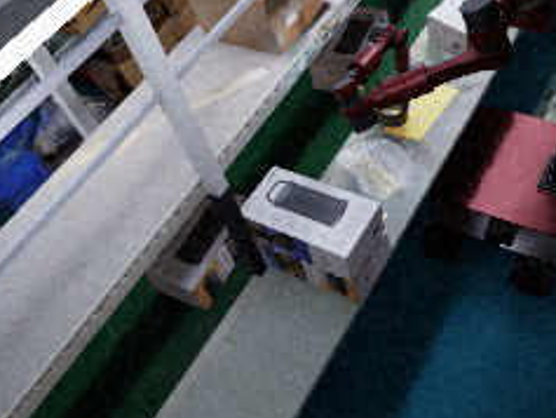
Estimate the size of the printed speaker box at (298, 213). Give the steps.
True size ≈ 37.3 cm
Edge pixels: (253, 194), (374, 246)
Size in pixels = sqrt((374 - 253)^2 + (246 - 194)^2) = 132 px
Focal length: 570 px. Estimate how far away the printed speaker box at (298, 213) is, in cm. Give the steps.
Depth = focal length * true size / size in pixels = 570 * 37.3 / 132 = 161.1 cm
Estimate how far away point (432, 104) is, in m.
2.025
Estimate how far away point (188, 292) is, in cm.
166.5
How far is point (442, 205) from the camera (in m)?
2.439
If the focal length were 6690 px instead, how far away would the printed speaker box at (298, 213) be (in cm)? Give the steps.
Depth = focal length * true size / size in pixels = 6690 * 37.3 / 132 = 1890.4 cm
